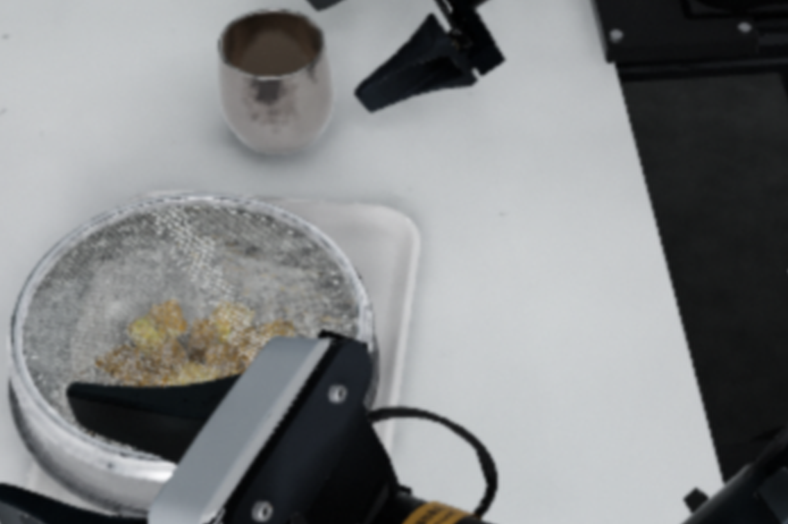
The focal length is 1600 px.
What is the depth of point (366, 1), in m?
1.171
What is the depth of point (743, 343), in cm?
194.6
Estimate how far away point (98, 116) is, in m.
1.072
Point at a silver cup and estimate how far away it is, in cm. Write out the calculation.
Location: (282, 91)
Edges: (277, 9), (277, 153)
Apparent size = 153 - 9 = 144 px
Actual size ≈ 9.4 cm
Depth = focal length · actual size / apparent size = 1600 · 9.4 / 144 = 104.4 cm
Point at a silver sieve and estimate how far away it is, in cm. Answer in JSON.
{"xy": [198, 216], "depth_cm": 95.0}
